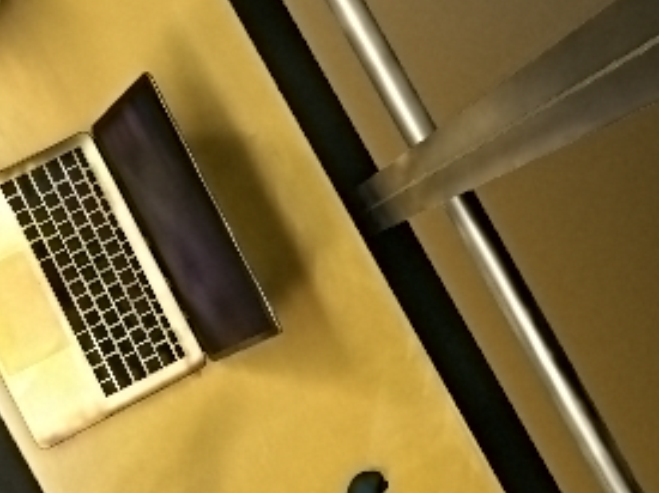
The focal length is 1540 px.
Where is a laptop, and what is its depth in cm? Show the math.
Position in the image: (15, 247)
Edges: (38, 152), (161, 389)
Apparent size = √((161 - 38)² + (389 - 152)²) = 267 px
Actual size ≈ 30.3 cm
Distance = focal length · actual size / apparent size = 1540 · 30.3 / 267 = 174.8 cm
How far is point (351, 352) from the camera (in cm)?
178.2
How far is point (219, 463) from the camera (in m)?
1.75
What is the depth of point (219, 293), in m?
1.65
